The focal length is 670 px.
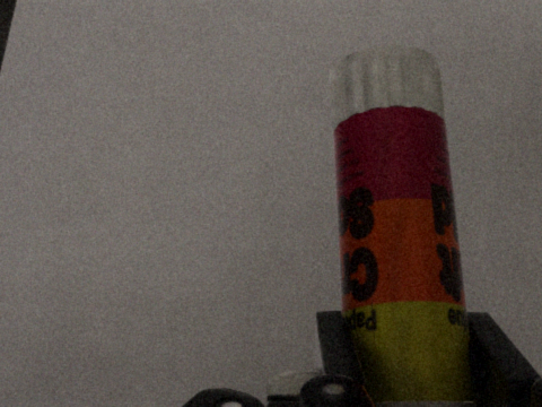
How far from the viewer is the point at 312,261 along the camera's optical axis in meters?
0.30

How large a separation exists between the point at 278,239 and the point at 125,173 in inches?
2.89

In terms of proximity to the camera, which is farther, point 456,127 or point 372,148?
point 456,127

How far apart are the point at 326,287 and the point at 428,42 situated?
0.400ft

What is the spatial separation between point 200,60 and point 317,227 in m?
0.09

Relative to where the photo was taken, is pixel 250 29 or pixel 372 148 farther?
pixel 250 29

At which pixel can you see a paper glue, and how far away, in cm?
(392, 195), 15.4 cm

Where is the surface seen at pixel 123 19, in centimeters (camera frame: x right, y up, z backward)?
(-6.6, 8.3, -30.0)

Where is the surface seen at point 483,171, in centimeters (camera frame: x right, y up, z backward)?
(9.7, 1.5, -30.4)

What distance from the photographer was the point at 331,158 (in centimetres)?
30.0

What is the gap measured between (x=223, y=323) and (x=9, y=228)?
102mm

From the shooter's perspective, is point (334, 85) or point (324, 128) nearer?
point (334, 85)

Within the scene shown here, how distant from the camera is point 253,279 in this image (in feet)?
0.96

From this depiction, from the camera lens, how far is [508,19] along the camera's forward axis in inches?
12.24

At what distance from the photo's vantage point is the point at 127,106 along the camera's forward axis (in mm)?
297

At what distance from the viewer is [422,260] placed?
148mm

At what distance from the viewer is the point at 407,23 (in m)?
0.31

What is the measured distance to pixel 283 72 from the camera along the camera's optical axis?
0.30m
